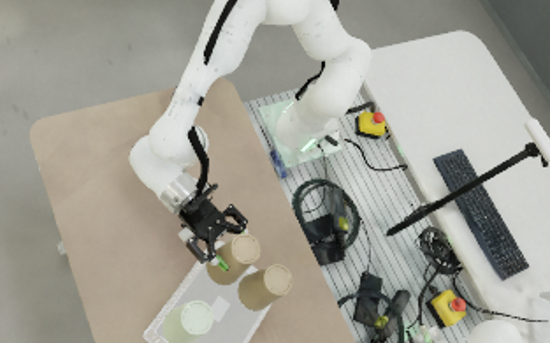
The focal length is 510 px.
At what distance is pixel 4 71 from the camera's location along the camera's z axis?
2223 millimetres

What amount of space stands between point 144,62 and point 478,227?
168.1 centimetres

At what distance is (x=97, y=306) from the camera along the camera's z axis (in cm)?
117.8

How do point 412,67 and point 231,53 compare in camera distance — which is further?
point 412,67

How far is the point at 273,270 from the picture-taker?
43.76 inches

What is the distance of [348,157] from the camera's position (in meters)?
1.773

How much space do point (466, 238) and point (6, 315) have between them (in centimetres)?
166.7

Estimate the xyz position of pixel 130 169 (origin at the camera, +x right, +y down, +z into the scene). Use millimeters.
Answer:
(-381, -5, 1327)

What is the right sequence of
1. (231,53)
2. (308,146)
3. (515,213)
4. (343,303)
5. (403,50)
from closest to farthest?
(231,53)
(343,303)
(308,146)
(515,213)
(403,50)

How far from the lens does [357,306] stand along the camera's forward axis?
1557 mm

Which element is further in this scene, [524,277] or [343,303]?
[524,277]

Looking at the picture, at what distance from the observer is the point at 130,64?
8.082ft

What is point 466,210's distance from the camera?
5.744ft

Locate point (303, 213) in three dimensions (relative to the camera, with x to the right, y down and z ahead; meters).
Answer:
(0.085, 0.130, 1.620)

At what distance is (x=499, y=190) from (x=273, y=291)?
111.5 cm

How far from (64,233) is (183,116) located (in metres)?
0.446

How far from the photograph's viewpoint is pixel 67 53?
2.365 meters

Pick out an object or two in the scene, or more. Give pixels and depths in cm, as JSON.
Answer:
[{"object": "green cup", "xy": [174, 328], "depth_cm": 105.0}, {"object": "keyboard", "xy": [473, 213], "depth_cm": 174.6}, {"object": "brown cup", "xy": [234, 255], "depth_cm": 107.4}, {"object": "emergency stop button", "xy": [441, 303], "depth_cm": 160.5}]
